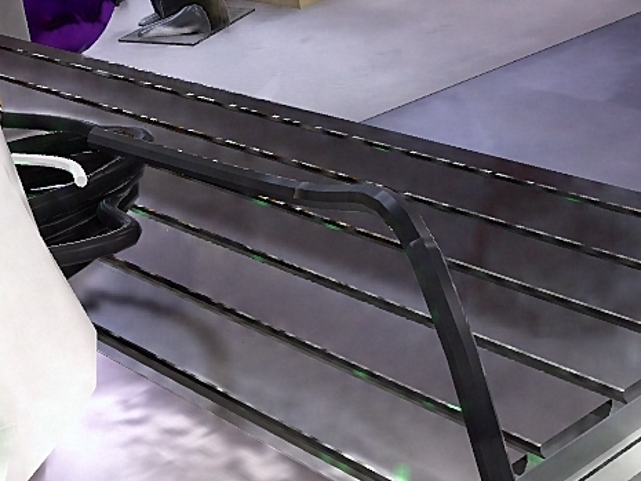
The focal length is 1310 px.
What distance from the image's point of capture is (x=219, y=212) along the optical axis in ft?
1.444

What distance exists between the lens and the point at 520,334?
1.104 ft

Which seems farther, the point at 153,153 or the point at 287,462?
the point at 153,153

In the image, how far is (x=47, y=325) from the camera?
0.864ft

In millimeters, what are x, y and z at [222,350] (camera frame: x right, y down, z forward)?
(-26, 29, 348)

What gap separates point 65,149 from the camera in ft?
1.465

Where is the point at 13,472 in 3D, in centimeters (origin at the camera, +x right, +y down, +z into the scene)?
(-5.5, 4.1, 23.6)

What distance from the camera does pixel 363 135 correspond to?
49.7cm

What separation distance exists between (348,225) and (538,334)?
0.326 ft

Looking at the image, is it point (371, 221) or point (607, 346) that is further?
point (371, 221)

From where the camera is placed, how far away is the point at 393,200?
0.800 ft

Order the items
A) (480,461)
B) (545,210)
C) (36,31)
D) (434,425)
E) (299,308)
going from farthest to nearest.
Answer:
(36,31) → (545,210) → (299,308) → (434,425) → (480,461)

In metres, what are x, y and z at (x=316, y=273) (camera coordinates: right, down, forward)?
(-0.001, 0.010, 0.387)

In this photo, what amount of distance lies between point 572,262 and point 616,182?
2.130 meters

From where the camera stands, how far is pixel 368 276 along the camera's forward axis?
0.380 meters

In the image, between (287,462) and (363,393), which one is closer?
(287,462)

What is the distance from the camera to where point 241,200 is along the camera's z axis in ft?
1.472

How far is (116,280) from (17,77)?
26.8cm

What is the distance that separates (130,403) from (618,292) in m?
0.135

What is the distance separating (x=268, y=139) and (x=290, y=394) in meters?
0.199

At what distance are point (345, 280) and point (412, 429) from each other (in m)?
0.086

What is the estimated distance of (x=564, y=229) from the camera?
39.4 centimetres

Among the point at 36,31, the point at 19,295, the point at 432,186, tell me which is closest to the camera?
the point at 19,295
